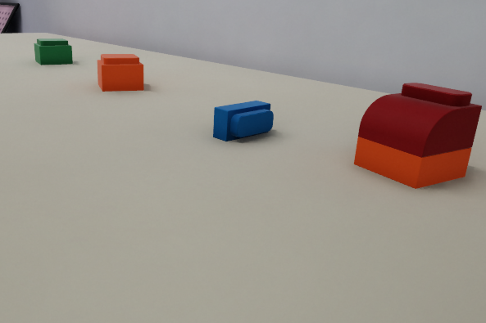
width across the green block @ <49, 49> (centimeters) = 2.6
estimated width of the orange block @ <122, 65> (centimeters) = 3.6
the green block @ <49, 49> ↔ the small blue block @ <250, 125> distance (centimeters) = 30.1
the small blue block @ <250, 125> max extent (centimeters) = 3.2
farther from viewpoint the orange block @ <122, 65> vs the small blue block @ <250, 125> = orange block
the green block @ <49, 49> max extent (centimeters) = 3.9
